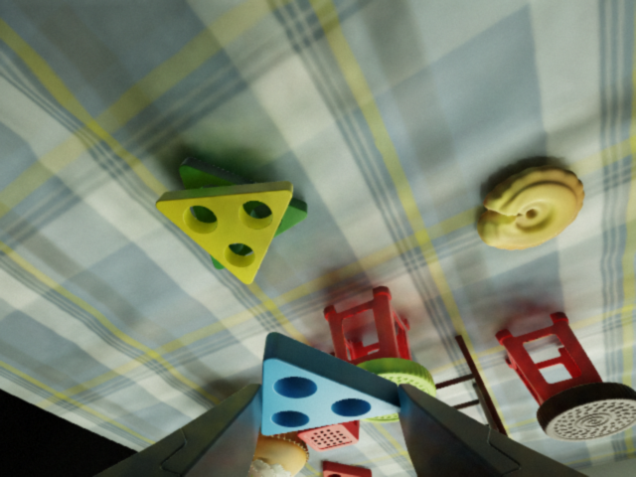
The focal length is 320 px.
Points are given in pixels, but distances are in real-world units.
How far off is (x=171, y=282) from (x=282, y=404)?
3.77 inches

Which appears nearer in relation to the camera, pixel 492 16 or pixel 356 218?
pixel 492 16

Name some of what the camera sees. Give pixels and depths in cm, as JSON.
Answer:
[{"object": "yellow triangle", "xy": [258, 231], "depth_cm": 12.8}, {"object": "green triangle", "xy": [194, 169], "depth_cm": 12.1}, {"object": "small tart", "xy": [519, 218], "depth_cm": 13.8}, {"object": "small table", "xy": [489, 415], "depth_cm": 18.4}, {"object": "red stool", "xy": [381, 306], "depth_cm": 16.1}, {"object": "blue triangle", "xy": [332, 398], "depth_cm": 10.0}]

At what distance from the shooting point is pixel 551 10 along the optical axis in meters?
0.101

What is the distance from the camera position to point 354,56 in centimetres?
10.8

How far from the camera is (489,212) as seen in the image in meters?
0.141

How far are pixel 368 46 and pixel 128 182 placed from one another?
0.107 m

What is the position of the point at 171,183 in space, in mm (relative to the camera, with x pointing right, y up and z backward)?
(-61, 23, -134)

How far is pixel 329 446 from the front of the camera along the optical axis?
19.0cm

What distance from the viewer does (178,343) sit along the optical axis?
7.77 inches

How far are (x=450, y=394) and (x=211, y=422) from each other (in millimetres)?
209

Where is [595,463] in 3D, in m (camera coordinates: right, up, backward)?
(0.269, -0.218, -0.310)

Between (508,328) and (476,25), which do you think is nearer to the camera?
(476,25)

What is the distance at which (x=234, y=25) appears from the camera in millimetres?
103

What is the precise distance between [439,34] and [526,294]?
14.1 cm

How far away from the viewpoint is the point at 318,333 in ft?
0.630

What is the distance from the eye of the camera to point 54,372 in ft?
0.695

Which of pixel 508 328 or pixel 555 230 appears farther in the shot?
pixel 508 328
